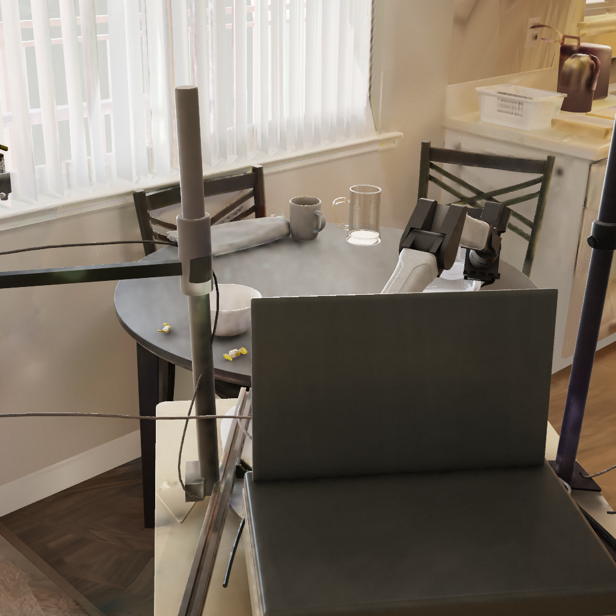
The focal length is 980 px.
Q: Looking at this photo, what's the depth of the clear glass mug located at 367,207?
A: Around 272 cm
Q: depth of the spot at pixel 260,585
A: Around 110 cm
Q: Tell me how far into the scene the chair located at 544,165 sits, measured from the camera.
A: Around 325 cm
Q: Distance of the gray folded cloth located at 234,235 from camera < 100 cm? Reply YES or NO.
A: NO
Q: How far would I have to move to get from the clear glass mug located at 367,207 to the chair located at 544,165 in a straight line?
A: Around 83 cm
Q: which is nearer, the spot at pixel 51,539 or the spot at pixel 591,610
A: The spot at pixel 591,610
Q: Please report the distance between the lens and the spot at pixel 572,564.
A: Around 114 cm
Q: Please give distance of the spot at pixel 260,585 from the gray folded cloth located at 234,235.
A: Around 171 cm
